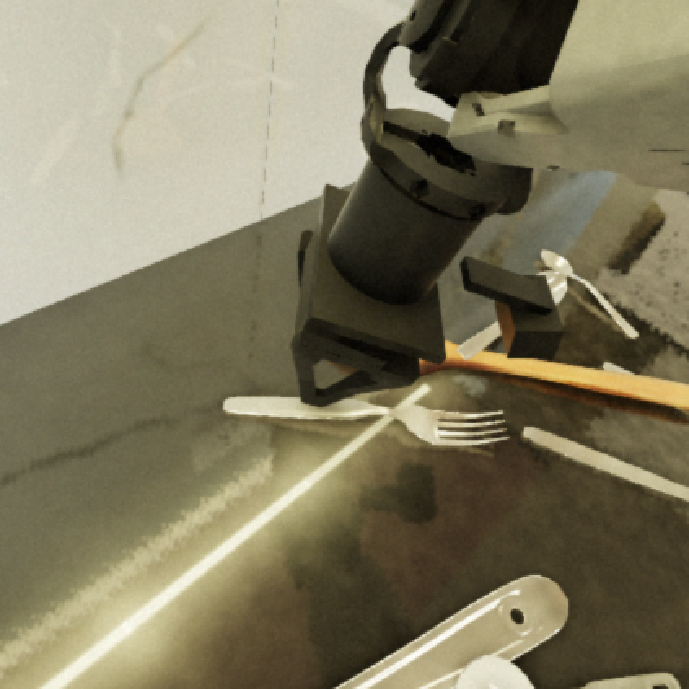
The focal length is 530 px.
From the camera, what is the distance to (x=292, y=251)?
18.07 inches

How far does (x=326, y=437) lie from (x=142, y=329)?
0.15 m

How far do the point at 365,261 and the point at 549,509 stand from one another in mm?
216

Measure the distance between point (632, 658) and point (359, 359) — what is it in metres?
0.22

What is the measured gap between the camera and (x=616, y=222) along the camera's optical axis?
0.58 meters

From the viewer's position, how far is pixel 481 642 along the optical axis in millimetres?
282

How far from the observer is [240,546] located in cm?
29.3

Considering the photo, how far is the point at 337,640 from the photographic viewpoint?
0.897ft

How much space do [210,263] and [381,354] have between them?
0.754 feet

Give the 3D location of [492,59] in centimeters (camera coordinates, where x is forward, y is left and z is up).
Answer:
(16.1, -4.6, 8.9)

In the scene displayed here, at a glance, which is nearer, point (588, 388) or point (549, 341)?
point (549, 341)

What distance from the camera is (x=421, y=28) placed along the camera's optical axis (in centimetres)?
16.9

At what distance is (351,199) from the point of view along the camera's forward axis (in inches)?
9.19

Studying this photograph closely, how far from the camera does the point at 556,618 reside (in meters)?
0.30

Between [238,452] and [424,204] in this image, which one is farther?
[238,452]

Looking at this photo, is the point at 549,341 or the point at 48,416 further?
the point at 48,416

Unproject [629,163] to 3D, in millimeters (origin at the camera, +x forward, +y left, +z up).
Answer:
(153, -83, 53)
